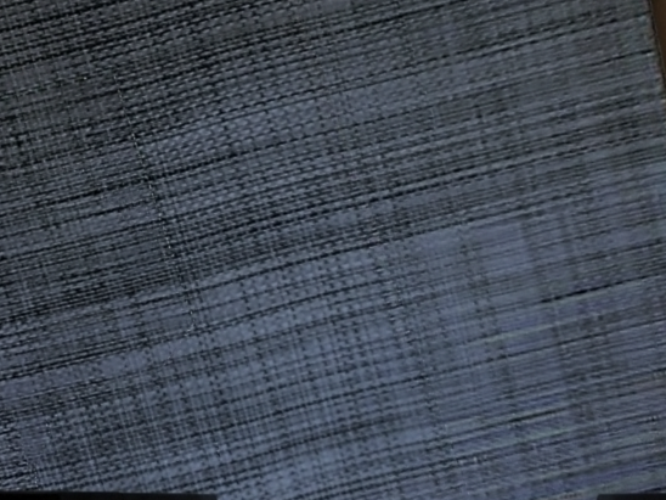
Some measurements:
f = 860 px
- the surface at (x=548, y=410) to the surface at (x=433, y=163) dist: 3.7 inches
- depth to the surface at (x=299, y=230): 11.5 inches
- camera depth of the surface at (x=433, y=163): 11.3 inches
